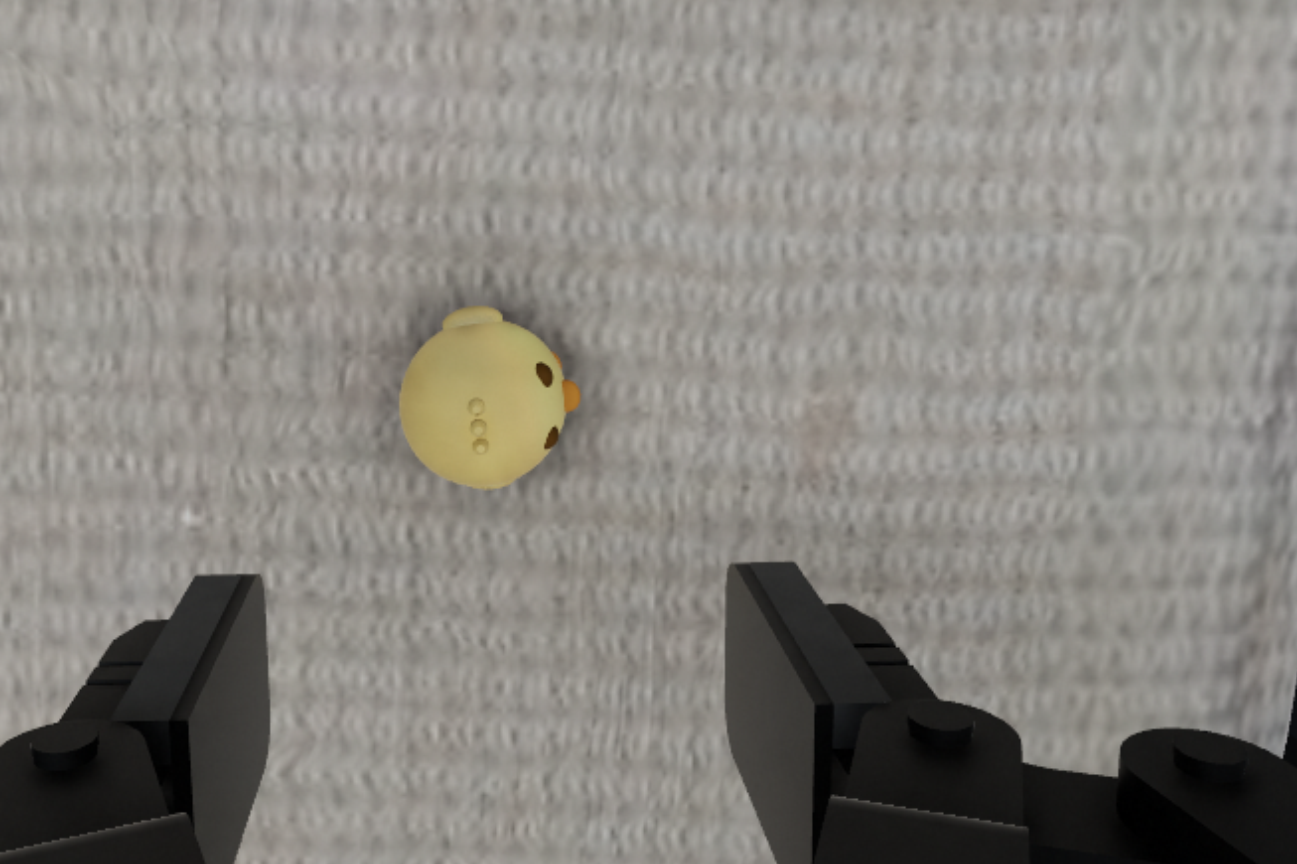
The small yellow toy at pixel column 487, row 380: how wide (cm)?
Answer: 3.2
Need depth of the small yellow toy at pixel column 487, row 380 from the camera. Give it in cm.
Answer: 25.8
